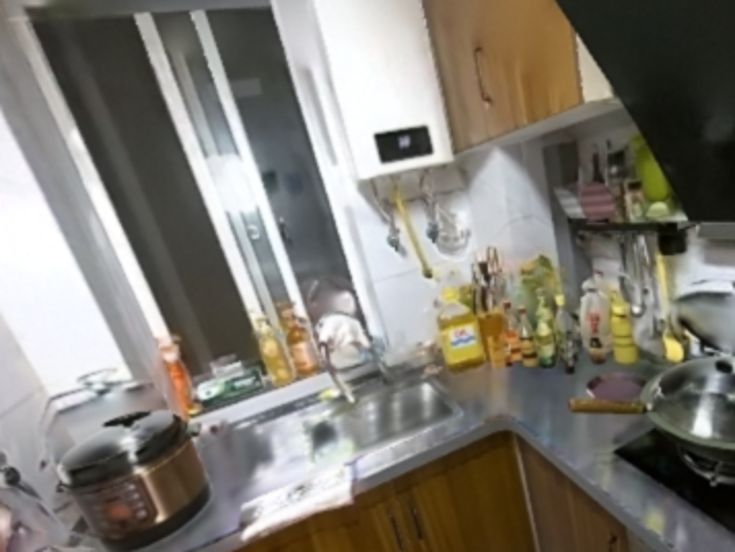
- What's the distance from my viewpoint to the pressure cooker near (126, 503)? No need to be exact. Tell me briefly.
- Close to 1.17 metres.
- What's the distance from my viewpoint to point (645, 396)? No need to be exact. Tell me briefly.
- Close to 0.84 metres.
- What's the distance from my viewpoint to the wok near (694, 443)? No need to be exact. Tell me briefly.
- Close to 0.66 metres.
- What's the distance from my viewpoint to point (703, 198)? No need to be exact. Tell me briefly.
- Close to 0.93 metres.
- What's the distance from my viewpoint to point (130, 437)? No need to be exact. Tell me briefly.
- Close to 1.23 metres.
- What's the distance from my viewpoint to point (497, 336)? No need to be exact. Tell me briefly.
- Close to 1.60 metres.
